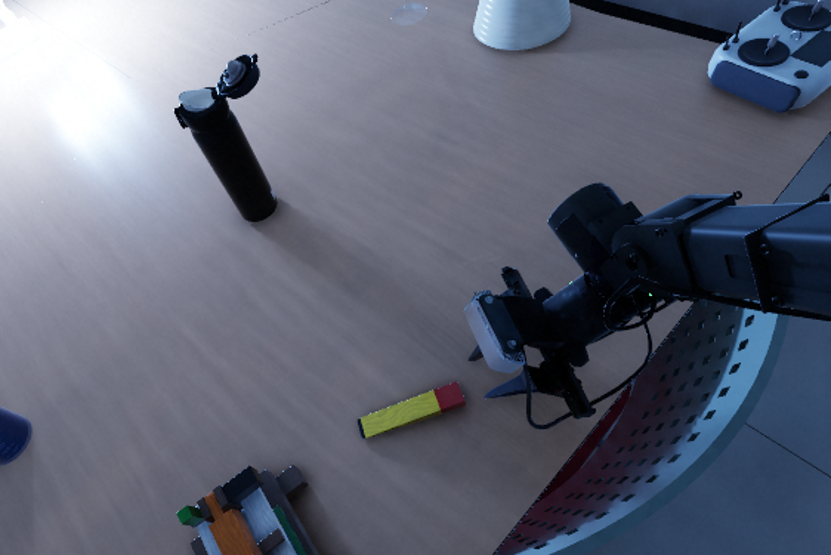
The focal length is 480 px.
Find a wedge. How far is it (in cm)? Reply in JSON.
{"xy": [371, 425], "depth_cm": 57.7}
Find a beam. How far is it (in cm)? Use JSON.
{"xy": [244, 552], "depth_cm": 43.8}
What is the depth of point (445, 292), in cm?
65.1
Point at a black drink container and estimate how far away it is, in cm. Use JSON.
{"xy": [243, 172], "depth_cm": 70.3}
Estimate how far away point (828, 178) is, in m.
1.435
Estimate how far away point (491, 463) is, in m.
0.532
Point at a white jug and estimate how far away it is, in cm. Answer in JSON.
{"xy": [516, 8], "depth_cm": 81.2}
